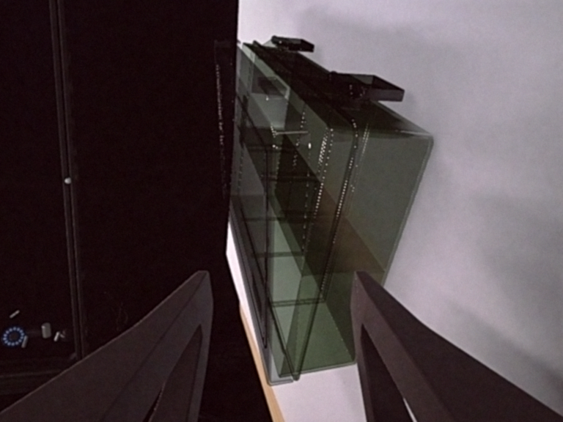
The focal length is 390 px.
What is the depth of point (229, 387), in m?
1.456
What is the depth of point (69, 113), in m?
1.036
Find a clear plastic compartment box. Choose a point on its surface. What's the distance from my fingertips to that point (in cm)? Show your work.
Where the fingertips would meet: pixel (281, 287), depth ≈ 11.3 cm
Clear plastic compartment box: pixel (317, 168), depth ≈ 24.5 cm
Ahead = object depth - fingertip depth = 24.5 - 11.3 = 13.2 cm
Right of the fingertips ≈ 2.3 cm
Down from the fingertips ≈ -4.9 cm
Distance = √(ahead² + right² + down²) = √(13.2² + 2.3² + (-4.9)²) = 14.3 cm
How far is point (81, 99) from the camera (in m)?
1.214
